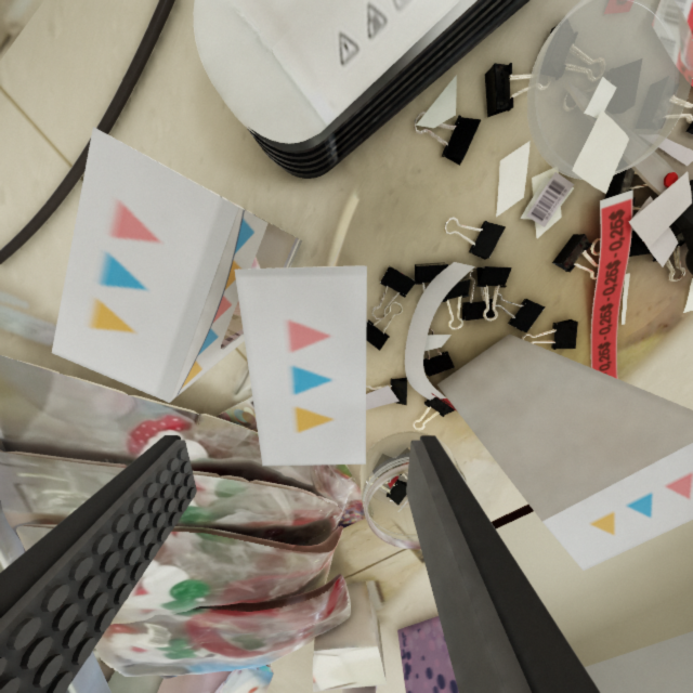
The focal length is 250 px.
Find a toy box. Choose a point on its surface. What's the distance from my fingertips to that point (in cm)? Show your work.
Where the fingertips would meet: at (305, 449), depth ≈ 8.4 cm
Toy box: at (290, 393), depth ≈ 9.5 cm
Forward = object depth − fingertip depth = 9.5 − 8.4 = 1.1 cm
Right of the fingertips ≈ -0.8 cm
Down from the fingertips ≈ -1.6 cm
Total distance = √(forward² + right² + down²) = √(1.1² + (-0.8)² + (-1.6)²) = 2.1 cm
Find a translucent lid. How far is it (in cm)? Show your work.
Position in the image: (661, 59)
Edges: (528, 89), (689, 89)
Span in the image = 689 − 528 = 161 px
Real span ≈ 10.7 cm
Depth = focal length × real span ÷ span in the image = 250 × 10.7 ÷ 161 = 16.6 cm
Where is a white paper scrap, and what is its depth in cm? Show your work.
Position in the image: (650, 221)
Edges: (657, 197), (676, 219)
Span in the image = √((676 − 657)² + (219 − 197)²) = 29 px
Real span ≈ 2.2 cm
Depth = focal length × real span ÷ span in the image = 250 × 2.2 ÷ 29 = 19.0 cm
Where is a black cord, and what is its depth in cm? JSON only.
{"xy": [130, 73], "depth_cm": 17.0}
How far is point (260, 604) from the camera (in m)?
0.242
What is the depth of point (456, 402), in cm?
21.0
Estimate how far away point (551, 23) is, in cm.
16.6
